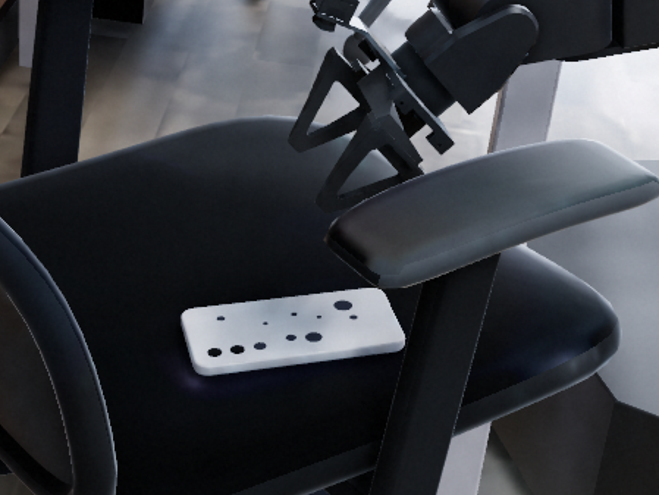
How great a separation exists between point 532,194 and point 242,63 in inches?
74.33

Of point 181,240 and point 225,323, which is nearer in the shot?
point 225,323

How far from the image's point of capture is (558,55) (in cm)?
116.2

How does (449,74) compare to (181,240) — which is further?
(181,240)

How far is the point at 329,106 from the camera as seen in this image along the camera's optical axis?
2.784 meters

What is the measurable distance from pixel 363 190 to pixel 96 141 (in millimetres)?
1464

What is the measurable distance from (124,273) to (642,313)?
0.658m

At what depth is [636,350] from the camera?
5.526 feet

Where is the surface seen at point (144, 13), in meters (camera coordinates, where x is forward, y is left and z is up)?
(3.027, 0.338, 0.428)

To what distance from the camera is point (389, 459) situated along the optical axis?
44.89 inches

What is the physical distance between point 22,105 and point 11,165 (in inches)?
8.73

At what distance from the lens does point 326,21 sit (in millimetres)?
1136

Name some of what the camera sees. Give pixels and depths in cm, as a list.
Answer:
- black office chair [11, 340]: 107.5 cm
- white spotted slab [366, 312]: 127.3 cm

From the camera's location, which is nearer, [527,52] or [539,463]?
[527,52]

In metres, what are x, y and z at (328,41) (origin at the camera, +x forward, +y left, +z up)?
(3.052, 0.002, 0.384)

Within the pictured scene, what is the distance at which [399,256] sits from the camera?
101.2cm

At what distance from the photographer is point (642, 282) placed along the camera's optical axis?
1820 millimetres

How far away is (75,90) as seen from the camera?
1.517m
